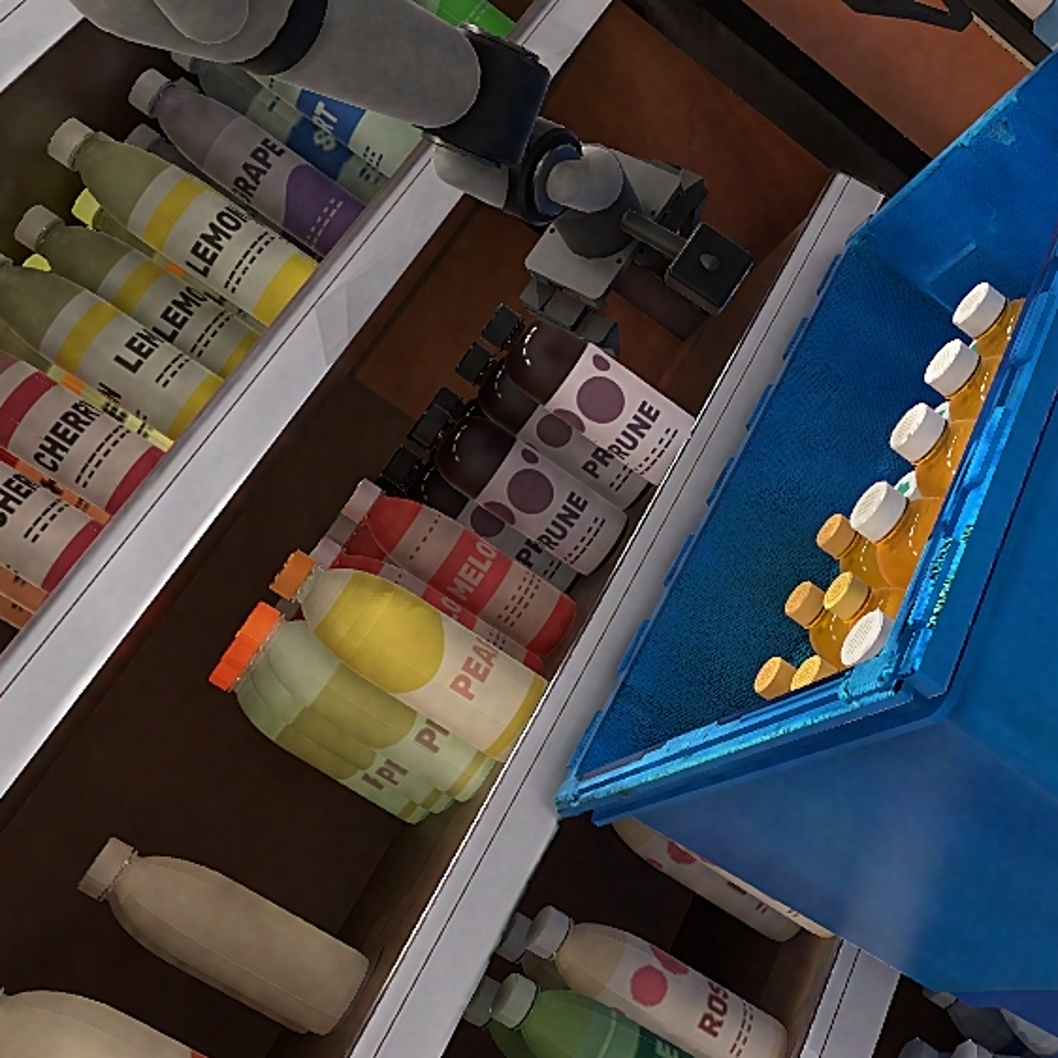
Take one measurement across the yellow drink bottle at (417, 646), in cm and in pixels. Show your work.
Real size ≈ 6.8 cm
Edges: (389, 692), (440, 611)
Size in the image = sqrt((440 - 389)^2 + (692 - 611)^2) = 96 px
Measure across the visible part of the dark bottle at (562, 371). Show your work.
Real size ≈ 18.2 cm
Edges: (489, 320), (677, 452)
Size in the image = sqrt((677 - 489)^2 + (452 - 320)^2) = 230 px
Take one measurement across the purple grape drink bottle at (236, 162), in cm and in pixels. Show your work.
Real size ≈ 5.6 cm
Edges: (222, 184), (261, 129)
Size in the image = sqrt((261 - 222)^2 + (184 - 129)^2) = 67 px
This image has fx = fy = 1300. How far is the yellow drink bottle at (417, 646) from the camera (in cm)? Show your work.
Depth = focal length * real size / size in the image = 1300 * 6.8 / 96 = 92.1 cm
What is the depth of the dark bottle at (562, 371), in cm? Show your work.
Depth = focal length * real size / size in the image = 1300 * 18.2 / 230 = 102.9 cm
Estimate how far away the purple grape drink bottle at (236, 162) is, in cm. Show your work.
Depth = focal length * real size / size in the image = 1300 * 5.6 / 67 = 108.7 cm
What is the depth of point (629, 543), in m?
1.007
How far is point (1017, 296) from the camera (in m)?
1.117
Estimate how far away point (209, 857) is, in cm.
111.8
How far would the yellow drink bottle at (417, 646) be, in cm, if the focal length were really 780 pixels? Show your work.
Depth = focal length * real size / size in the image = 780 * 6.8 / 96 = 55.2 cm
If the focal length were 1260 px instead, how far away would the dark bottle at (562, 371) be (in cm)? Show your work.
Depth = focal length * real size / size in the image = 1260 * 18.2 / 230 = 99.7 cm
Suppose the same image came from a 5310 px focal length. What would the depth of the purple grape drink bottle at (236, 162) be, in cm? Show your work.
Depth = focal length * real size / size in the image = 5310 * 5.6 / 67 = 443.8 cm
